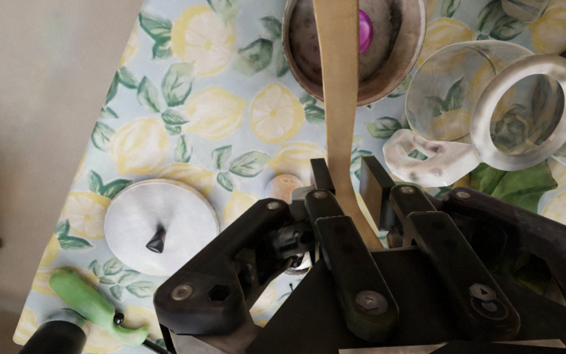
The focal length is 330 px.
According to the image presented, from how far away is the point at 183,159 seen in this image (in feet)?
1.46

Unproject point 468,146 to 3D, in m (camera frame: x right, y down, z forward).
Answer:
(0.190, -0.031, 0.337)

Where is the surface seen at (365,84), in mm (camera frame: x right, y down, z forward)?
(106, -118, 423)

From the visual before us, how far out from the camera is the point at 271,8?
1.274 feet

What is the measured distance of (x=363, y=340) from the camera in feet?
0.23

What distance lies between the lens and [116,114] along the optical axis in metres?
0.41

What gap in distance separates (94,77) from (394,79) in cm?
104.5

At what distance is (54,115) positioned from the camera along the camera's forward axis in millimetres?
1115

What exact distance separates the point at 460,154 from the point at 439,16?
0.20 m

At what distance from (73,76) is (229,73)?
931 millimetres

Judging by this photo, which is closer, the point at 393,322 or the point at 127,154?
the point at 393,322

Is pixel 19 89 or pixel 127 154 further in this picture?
pixel 19 89

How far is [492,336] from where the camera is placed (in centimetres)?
6.7

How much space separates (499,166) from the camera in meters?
0.35

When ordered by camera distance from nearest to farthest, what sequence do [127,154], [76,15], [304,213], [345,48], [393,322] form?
1. [393,322]
2. [304,213]
3. [345,48]
4. [127,154]
5. [76,15]

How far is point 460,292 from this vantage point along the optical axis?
0.07m

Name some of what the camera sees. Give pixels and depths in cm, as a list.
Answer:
- clear round container [474,126]: 32.9 cm
- green lighter [89,303]: 48.8 cm
- silver pot lid [157,221]: 44.8 cm

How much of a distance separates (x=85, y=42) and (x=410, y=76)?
1.04m
